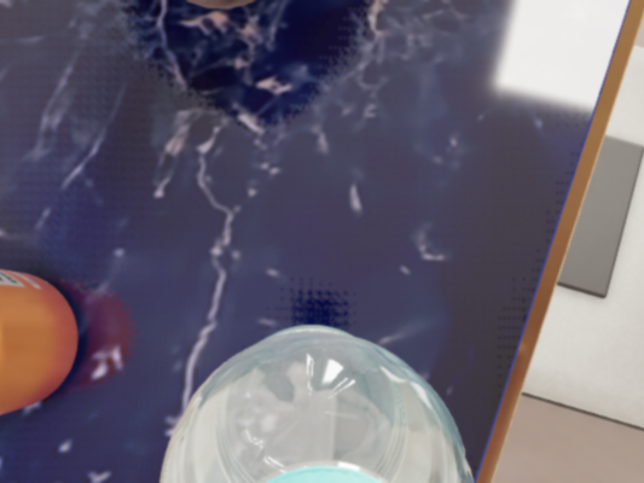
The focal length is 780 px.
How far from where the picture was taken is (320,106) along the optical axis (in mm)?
397

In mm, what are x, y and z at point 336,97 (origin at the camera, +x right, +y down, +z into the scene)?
(7, -74, 397)

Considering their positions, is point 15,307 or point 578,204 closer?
point 15,307

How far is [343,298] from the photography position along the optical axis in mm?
387

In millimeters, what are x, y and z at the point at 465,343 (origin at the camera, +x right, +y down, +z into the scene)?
(71, 50, 386)

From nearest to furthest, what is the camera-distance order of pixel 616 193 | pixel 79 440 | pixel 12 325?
1. pixel 12 325
2. pixel 79 440
3. pixel 616 193

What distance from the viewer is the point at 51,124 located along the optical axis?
0.40 m

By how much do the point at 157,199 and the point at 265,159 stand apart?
5.8cm

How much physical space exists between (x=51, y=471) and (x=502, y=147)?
0.900 feet

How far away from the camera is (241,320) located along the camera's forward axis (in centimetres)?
38.6

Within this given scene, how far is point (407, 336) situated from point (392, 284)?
27 mm

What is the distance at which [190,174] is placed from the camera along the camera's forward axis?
15.47 inches

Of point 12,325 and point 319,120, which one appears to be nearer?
point 12,325

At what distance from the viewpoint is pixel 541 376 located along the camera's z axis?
957 mm

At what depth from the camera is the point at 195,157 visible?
394 mm

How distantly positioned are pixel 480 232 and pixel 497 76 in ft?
0.27

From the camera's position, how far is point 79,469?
379mm

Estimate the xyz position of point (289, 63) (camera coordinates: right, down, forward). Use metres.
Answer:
(-0.017, -0.091, 0.399)

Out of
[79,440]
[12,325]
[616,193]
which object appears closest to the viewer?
[12,325]

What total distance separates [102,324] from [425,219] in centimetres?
16.9

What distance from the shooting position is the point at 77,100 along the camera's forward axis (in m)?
0.40

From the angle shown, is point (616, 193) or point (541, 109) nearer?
point (541, 109)

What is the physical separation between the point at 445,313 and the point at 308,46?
0.500 feet
